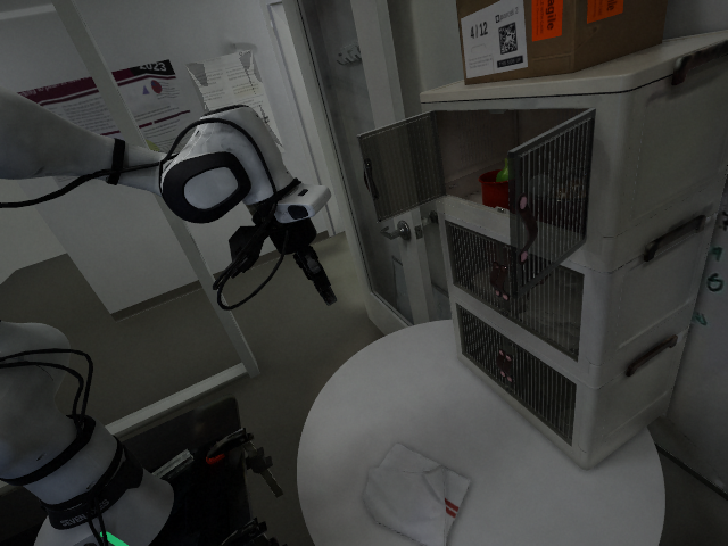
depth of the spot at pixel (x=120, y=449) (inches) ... 23.3
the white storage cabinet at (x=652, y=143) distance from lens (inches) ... 19.9
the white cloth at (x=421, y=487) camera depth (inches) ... 34.4
